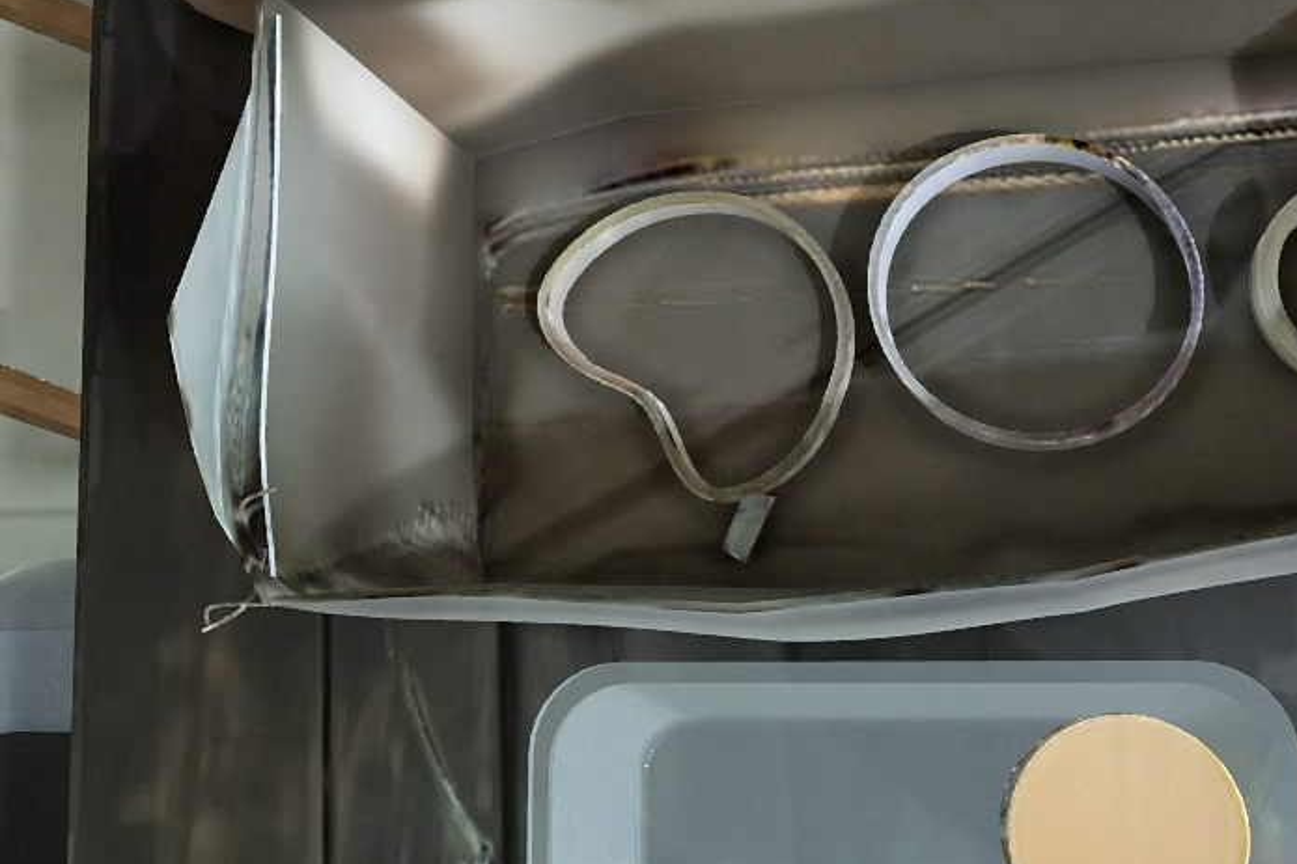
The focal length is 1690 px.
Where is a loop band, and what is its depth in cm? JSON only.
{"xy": [739, 538], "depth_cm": 44.9}
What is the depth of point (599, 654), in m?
0.46
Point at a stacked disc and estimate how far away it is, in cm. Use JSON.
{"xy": [1098, 822], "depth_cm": 33.9}
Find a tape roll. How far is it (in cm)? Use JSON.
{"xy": [1286, 219], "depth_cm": 42.2}
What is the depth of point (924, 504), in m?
0.45
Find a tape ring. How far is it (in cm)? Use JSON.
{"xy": [988, 152], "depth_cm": 44.2}
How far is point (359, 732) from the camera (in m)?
0.47
